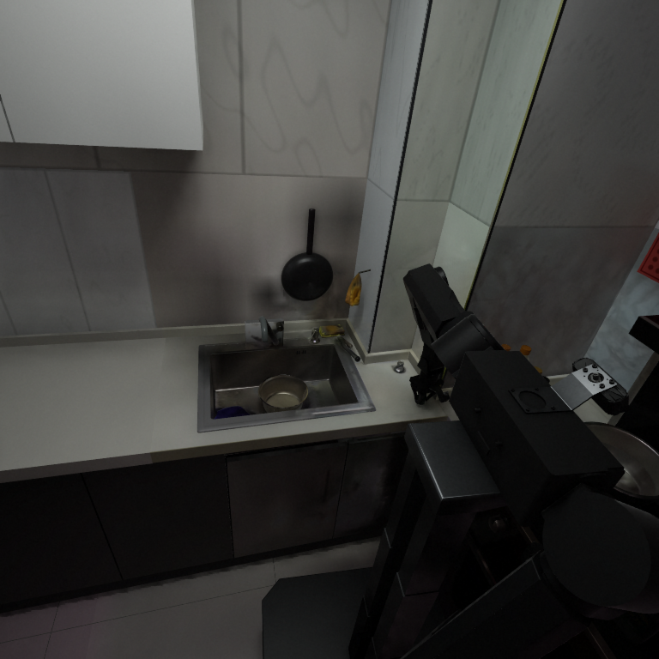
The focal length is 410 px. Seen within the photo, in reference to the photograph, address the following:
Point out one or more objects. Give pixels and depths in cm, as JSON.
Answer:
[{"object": "metal pot", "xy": [274, 397], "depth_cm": 167.7}, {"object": "steel sink", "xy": [328, 389], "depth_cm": 175.4}, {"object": "cabinet door", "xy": [302, 480], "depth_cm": 144.6}, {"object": "tap", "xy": [256, 337], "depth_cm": 160.8}, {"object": "frying pan", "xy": [314, 274], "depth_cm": 159.2}]

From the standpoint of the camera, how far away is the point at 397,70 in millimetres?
1199

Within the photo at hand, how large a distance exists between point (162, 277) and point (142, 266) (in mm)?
79

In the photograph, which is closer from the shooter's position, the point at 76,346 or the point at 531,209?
the point at 531,209

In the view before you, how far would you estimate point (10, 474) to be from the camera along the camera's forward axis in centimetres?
110.8

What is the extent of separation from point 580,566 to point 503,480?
0.482 feet

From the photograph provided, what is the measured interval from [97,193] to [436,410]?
4.398 ft

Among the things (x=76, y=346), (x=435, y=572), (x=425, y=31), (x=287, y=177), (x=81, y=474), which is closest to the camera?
(x=435, y=572)

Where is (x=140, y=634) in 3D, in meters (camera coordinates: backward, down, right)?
(-1.467, 1.098, -0.681)

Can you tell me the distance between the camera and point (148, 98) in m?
0.913

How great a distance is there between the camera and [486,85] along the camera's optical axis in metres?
1.113

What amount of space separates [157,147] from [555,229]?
1106mm

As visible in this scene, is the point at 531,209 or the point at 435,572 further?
the point at 531,209

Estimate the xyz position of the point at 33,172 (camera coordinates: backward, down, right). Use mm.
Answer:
(-1238, -478, -898)

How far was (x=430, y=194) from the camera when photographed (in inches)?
51.13

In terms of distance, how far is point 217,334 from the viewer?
5.555 ft

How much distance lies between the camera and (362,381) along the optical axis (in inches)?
59.95

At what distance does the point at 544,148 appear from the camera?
3.423 feet
